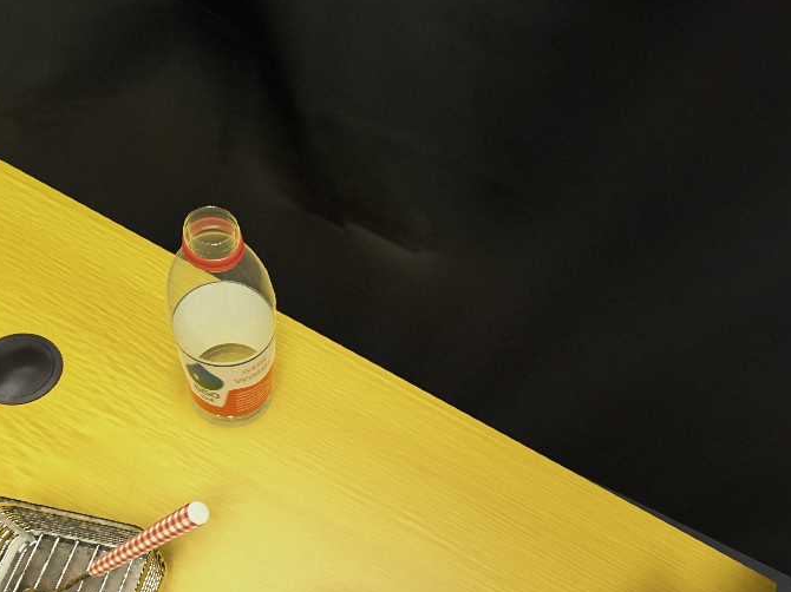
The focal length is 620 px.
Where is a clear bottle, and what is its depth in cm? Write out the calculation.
Location: (240, 329)
Endpoints: (166, 317), (276, 317)
Apparent span = 276 - 166 = 110 px
Physical span ~ 6.3 cm
Distance from the camera = focal length * physical span / apparent span = 620 * 6.3 / 110 = 35.5 cm
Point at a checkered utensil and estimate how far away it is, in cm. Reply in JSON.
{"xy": [189, 512], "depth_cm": 31.9}
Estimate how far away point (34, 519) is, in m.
0.37
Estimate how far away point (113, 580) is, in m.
0.42
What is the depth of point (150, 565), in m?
0.36
